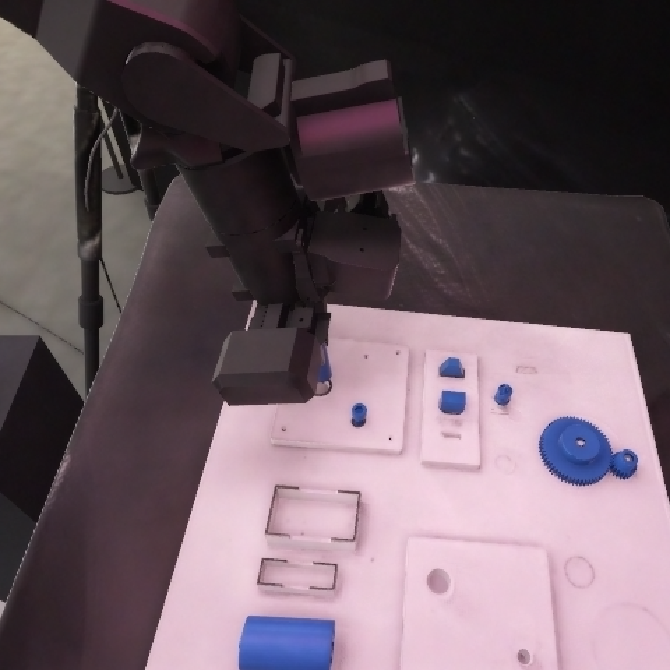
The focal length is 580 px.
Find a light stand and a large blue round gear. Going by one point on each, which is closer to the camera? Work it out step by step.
Light stand: at (85, 101), depth ≈ 63.9 cm
Large blue round gear: at (586, 472), depth ≈ 48.5 cm
Compare the depths: 48.5 < 63.9
Closer: large blue round gear
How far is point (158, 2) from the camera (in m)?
0.246
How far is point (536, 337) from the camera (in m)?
0.584
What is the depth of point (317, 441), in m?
0.482
